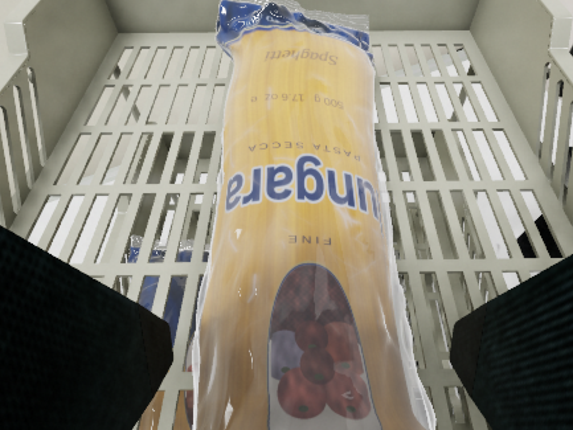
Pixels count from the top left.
1. Is the pasta bag at (289, 250) out past 4.3 centimeters from the camera? Return a boolean.
true
2. Which is further off, the point at (533, 23) or the point at (518, 265)?
The point at (533, 23) is the more distant one.
3. The point at (105, 291) or the point at (421, 54): which one is nearer the camera?
The point at (105, 291), I think.
4. In terms of distance from the camera, does the point at (98, 76) exceed the point at (57, 36)? Return a boolean.
true
5. Less than 10 centimeters from the camera: is that where the point at (211, 4) is? Return a boolean.
false
6. What is the distance between the pasta bag at (289, 250) and the point at (518, 265), measured point to point?
Looks like 9.2 centimeters.
